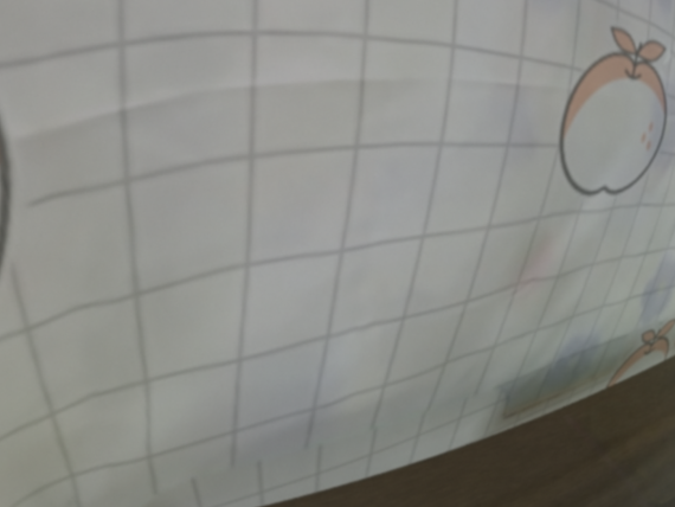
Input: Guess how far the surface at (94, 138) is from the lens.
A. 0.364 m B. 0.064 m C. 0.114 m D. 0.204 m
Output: D
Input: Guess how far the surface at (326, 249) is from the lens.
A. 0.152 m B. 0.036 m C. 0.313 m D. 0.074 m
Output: C
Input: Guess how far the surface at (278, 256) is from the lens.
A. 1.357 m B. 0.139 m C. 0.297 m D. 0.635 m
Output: C
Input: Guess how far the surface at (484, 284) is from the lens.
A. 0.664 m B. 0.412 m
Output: B
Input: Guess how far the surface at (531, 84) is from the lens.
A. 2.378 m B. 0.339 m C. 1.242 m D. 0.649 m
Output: B
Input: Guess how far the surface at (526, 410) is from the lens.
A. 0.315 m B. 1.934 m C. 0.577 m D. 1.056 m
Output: C
